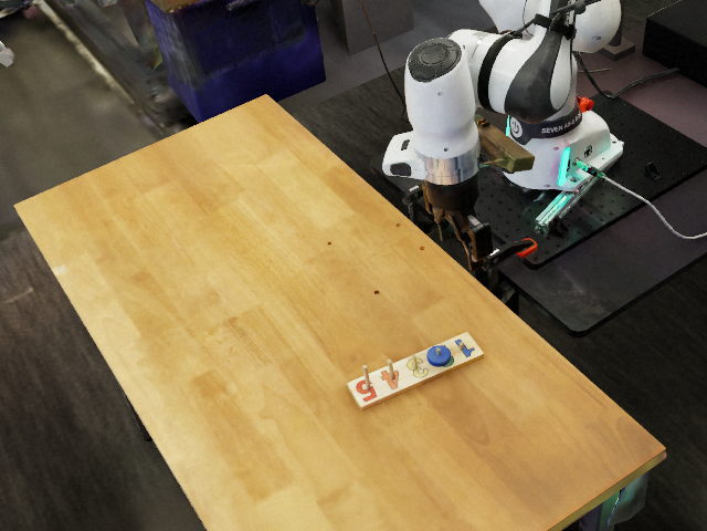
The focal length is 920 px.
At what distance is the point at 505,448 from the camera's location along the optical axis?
4.372ft

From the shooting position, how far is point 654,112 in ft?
6.109

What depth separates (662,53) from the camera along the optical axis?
1958 mm

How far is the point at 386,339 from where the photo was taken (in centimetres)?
150.9

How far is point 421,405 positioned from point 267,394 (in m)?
0.244

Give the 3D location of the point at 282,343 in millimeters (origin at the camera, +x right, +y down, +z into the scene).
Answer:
(-118, 129, 1528)

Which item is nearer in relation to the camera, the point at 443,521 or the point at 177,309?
the point at 443,521

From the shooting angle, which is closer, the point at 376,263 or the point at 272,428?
the point at 272,428

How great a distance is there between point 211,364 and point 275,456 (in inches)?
8.72

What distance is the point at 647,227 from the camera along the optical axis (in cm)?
162.5

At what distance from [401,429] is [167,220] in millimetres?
686

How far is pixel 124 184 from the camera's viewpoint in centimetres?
189.3

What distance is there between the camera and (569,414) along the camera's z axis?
136.3cm

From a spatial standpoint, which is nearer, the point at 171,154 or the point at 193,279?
the point at 193,279

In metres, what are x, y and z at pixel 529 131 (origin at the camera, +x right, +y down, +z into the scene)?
(0.304, -0.232, 1.592)

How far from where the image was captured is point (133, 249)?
5.715 feet

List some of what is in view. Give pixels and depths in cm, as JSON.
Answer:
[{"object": "blue round block", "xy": [439, 358], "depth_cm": 143.7}, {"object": "wooden peg board", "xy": [392, 383], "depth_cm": 142.7}]
